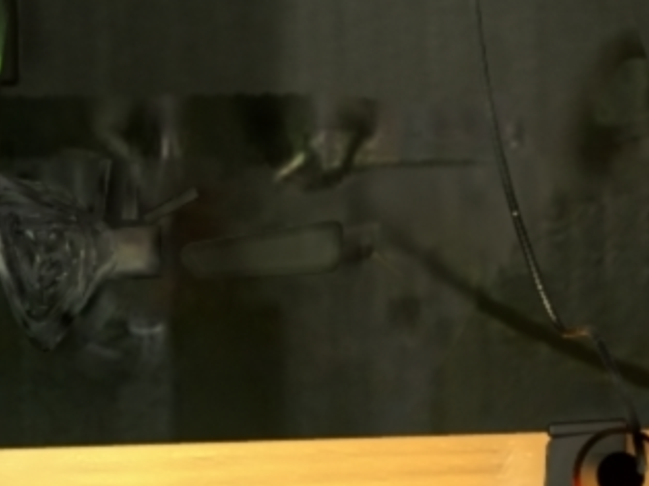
Let me know the depth of the point at (509, 344). [m] Just the number.

3.07

Estimate how far from the lens the point at (575, 112) is. [m] Just the number.

3.08

Is the camera more than 8 m away from the point at (263, 319)?

No

Depth estimate for the point at (366, 110), please. [m] Just the number.

3.08

distance camera the point at (492, 449)
[m] Just the number.

2.21

Depth to the point at (69, 176), please. [m] Just the number.

3.09

the depth at the point at (58, 356)? [m] Just the number.

3.08

How far do you reckon the point at (492, 449) is from the point at (509, 344)? [m] Just the number.

0.86

